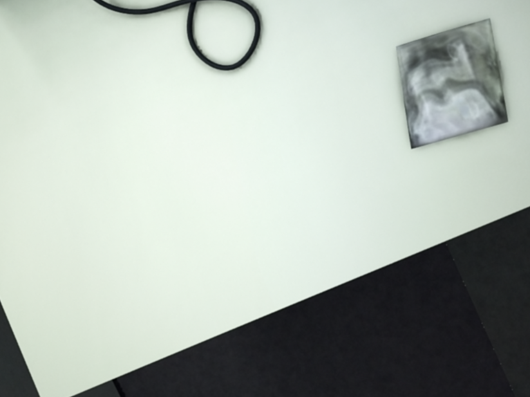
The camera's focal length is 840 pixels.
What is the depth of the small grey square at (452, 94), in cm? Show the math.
True size ≈ 12.7 cm
Opposite edges: (441, 32), (460, 135)
Size in the image = √((460 - 441)² + (135 - 32)²) = 105 px
Distance from the camera = focal length · true size / size in the image = 840 · 12.7 / 105 = 101.6 cm
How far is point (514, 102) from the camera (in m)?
0.998
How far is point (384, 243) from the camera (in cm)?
105.9
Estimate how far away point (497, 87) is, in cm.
99.5
